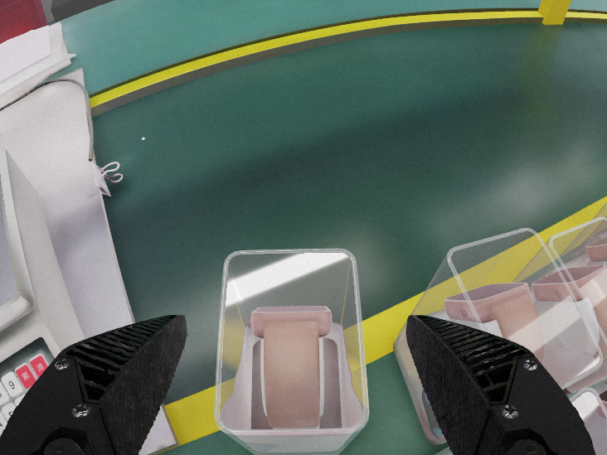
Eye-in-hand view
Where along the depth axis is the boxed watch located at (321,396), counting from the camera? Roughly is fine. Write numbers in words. fifteen centimetres
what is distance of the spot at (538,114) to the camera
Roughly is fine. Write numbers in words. fifty centimetres
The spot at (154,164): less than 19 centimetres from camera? no
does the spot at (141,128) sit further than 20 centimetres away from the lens yes
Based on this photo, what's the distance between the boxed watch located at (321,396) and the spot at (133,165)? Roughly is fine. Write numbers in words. thirty-seven centimetres
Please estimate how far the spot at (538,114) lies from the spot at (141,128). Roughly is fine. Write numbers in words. fifty-four centimetres
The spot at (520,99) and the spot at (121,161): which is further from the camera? the spot at (520,99)
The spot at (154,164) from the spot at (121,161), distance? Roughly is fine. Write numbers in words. five centimetres
